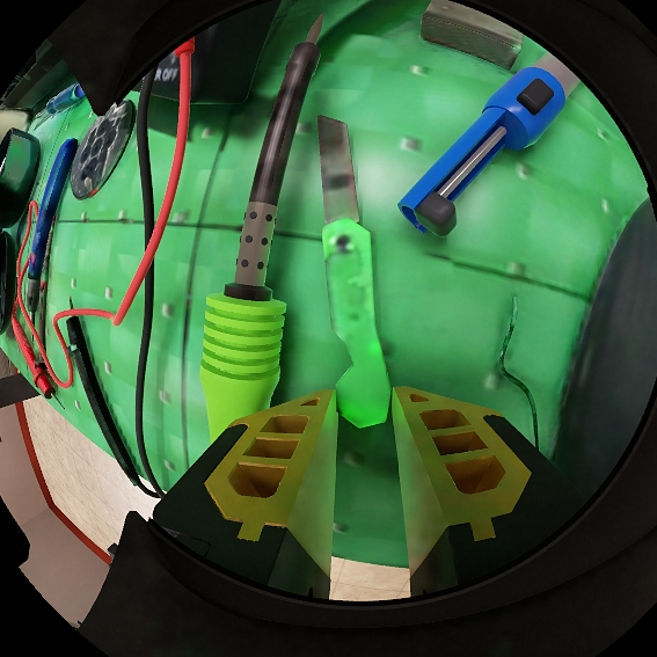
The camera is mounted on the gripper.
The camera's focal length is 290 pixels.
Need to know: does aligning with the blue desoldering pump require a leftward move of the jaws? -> no
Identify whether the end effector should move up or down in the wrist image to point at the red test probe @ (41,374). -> down
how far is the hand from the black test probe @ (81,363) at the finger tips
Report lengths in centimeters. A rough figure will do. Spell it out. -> sixteen centimetres
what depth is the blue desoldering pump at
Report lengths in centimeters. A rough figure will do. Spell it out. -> seven centimetres
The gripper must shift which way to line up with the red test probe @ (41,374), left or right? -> left
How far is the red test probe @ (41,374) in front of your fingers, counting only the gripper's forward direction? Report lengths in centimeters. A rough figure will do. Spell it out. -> one centimetre
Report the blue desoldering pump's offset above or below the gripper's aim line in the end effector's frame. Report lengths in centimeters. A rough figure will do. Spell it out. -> up by ten centimetres
